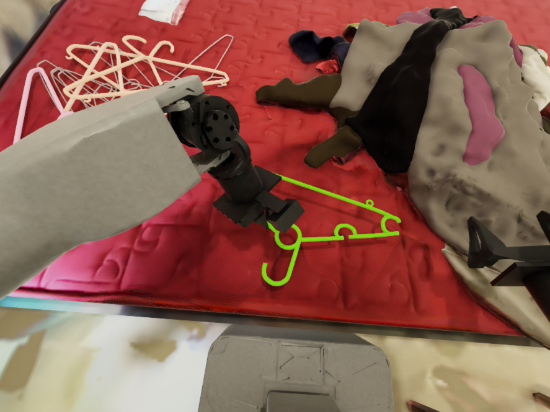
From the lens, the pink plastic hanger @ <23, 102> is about 0.535 m away.
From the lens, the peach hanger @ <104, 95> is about 0.509 m away.
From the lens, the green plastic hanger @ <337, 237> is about 0.392 m away.
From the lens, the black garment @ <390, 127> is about 0.481 m away.
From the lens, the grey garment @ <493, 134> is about 0.389 m away.
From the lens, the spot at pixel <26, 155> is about 0.148 m away.
